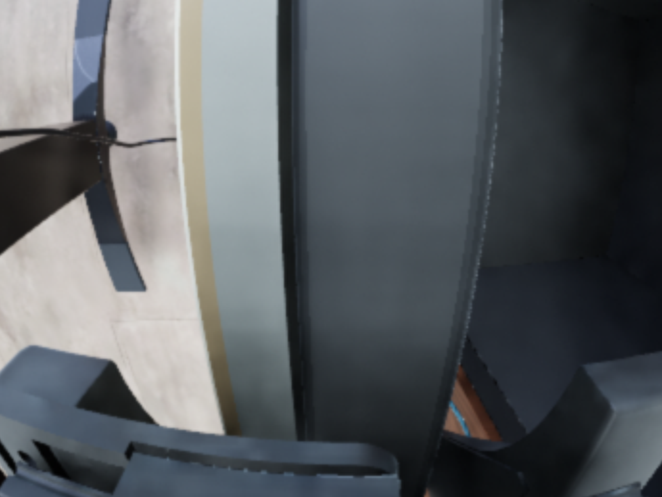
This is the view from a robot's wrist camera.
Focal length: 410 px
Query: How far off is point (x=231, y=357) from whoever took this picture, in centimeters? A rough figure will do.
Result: Approx. 7 centimetres
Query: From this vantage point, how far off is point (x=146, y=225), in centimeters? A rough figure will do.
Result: Approx. 85 centimetres
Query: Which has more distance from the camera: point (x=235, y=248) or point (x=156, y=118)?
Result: Point (x=156, y=118)
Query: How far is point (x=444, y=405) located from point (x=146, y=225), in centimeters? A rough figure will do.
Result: Approx. 89 centimetres
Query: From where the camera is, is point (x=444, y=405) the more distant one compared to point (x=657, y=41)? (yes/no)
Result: No
